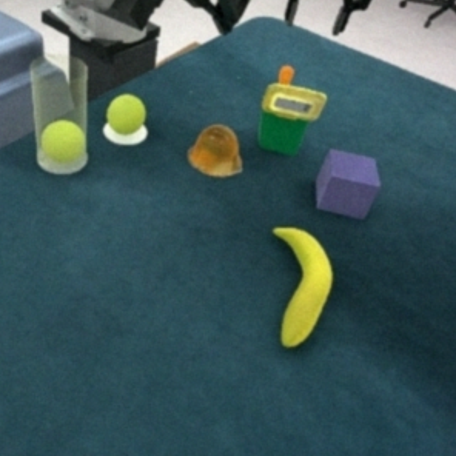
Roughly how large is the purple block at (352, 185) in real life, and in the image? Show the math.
Physical size: about 9.6 cm
Edges: (317, 177), (378, 191)
Apparent size = sqrt((378 - 317)^2 + (191 - 177)^2) = 63 px
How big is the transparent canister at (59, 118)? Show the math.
Physical size: about 17.1 cm
Edges: (58, 54), (60, 173)
Apparent size = sqrt((60 - 58)^2 + (173 - 54)^2) = 119 px
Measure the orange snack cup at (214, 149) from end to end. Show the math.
Physical size: about 7.8 cm
Edges: (214, 125), (214, 175)
Apparent size = 175 - 125 = 50 px
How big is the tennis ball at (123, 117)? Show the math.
Physical size: about 6.2 cm
Edges: (112, 128), (140, 101)
Apparent size = sqrt((140 - 112)^2 + (128 - 101)^2) = 39 px
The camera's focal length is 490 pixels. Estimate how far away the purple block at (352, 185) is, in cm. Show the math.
Distance = focal length * physical size / apparent size = 490 * 9.6 / 63 = 74.7 cm
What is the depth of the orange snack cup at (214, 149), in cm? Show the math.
Distance = focal length * physical size / apparent size = 490 * 7.8 / 50 = 76.4 cm
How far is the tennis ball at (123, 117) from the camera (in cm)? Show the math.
Distance = focal length * physical size / apparent size = 490 * 6.2 / 39 = 77.9 cm
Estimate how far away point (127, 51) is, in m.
1.06
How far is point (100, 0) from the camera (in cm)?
32.5
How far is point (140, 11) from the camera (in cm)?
34.6
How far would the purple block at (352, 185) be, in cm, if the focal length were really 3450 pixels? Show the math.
Distance = focal length * physical size / apparent size = 3450 * 9.6 / 63 = 525.7 cm
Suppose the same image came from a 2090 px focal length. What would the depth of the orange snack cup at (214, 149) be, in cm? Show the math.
Distance = focal length * physical size / apparent size = 2090 * 7.8 / 50 = 326.0 cm
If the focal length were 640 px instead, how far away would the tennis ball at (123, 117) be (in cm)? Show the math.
Distance = focal length * physical size / apparent size = 640 * 6.2 / 39 = 101.7 cm
